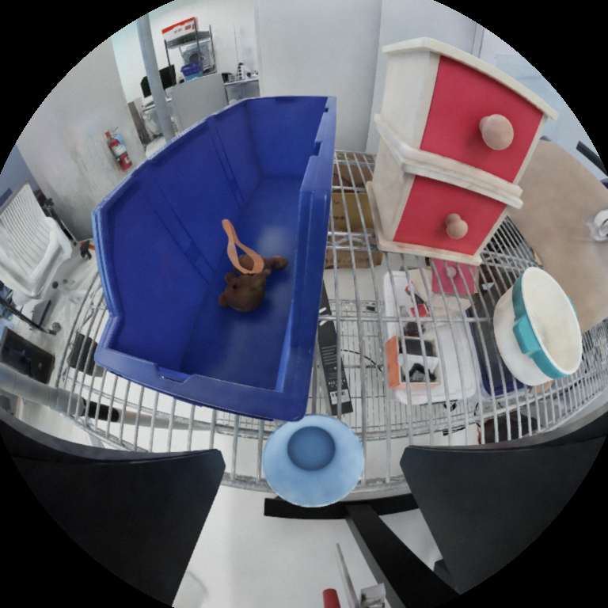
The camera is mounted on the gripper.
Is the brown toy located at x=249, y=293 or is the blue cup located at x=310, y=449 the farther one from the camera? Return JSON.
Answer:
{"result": "brown toy"}
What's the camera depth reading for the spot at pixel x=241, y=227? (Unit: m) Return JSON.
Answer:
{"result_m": 0.261}
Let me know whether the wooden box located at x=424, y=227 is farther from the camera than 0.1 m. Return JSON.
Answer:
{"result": true}
